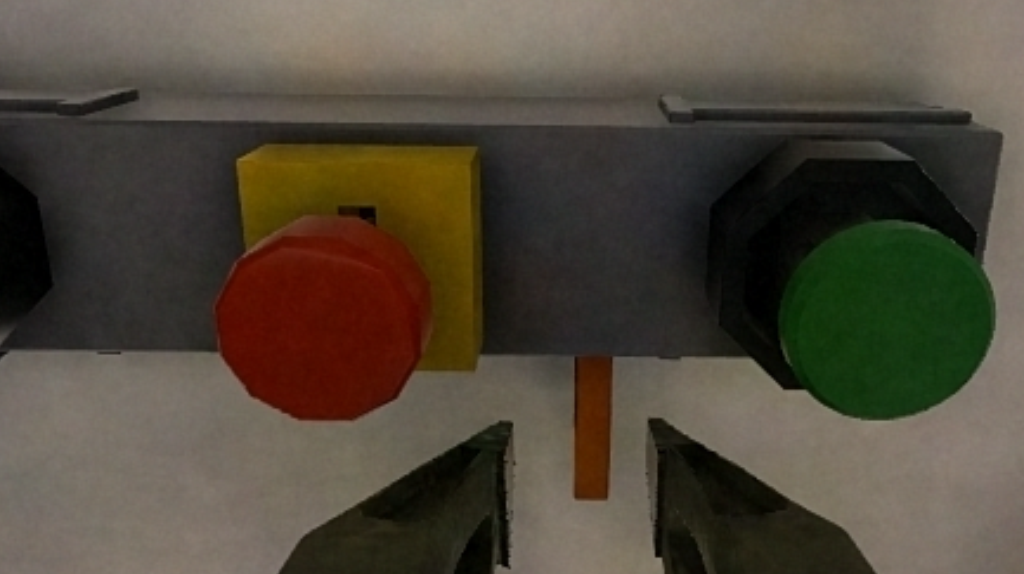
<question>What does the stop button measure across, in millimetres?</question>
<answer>31</answer>
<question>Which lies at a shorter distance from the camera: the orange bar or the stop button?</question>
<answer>stop button</answer>
